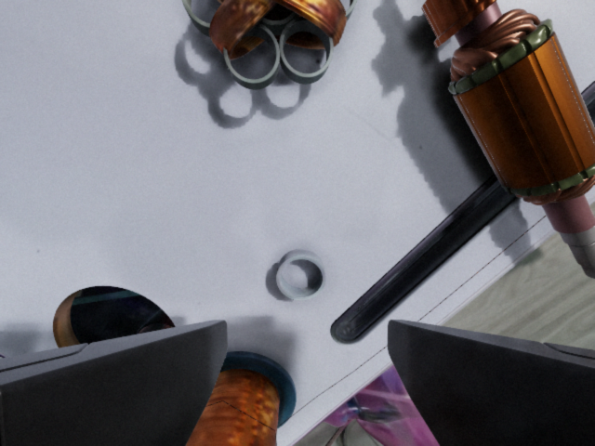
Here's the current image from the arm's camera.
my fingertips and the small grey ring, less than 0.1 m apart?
yes
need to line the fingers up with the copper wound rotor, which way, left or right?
right
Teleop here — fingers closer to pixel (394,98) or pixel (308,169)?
pixel (308,169)
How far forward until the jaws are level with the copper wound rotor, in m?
roughly 0.019 m
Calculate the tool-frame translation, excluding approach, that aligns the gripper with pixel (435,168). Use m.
right by 0.068 m, up by 0.059 m
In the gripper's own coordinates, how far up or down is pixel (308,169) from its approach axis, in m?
up by 0.059 m
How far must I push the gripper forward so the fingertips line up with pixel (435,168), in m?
roughly 0.050 m
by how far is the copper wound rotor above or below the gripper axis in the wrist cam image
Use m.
up by 0.060 m
